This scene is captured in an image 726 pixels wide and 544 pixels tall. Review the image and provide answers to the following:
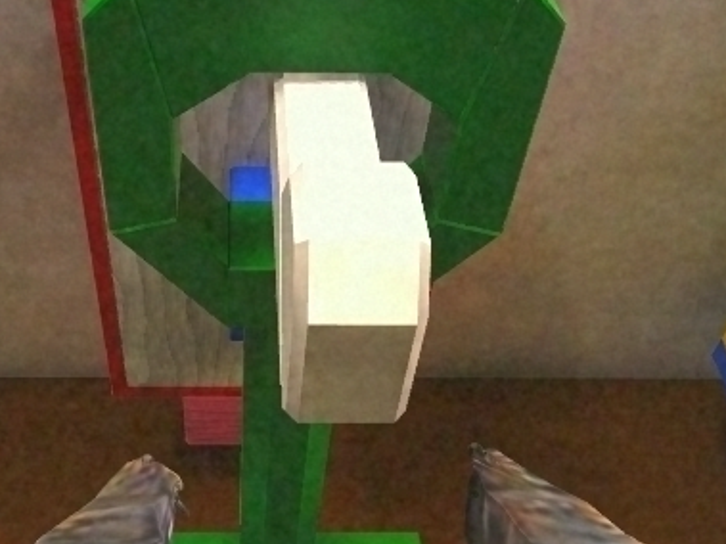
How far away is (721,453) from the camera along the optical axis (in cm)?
28.8

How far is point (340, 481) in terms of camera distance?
0.26 meters

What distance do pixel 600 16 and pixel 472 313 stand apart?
9.9 cm

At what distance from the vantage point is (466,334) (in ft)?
0.92

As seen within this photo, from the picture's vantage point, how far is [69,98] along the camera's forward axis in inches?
6.20

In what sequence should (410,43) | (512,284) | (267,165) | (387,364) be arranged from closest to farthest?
(387,364) → (410,43) → (267,165) → (512,284)

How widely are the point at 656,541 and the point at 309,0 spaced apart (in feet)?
0.76

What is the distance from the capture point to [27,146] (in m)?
0.21

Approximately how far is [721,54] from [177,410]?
17.7cm

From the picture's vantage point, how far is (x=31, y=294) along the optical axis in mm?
248

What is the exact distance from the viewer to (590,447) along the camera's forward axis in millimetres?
283

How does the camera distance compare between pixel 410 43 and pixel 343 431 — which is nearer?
pixel 410 43

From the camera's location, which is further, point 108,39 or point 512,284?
point 512,284

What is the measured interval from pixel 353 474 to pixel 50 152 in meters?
0.13

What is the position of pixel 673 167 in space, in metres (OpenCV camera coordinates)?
(0.078, -0.027, 0.239)

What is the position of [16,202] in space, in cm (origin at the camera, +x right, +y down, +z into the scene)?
(-9.0, -1.8, 22.3)

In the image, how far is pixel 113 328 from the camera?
20.5cm
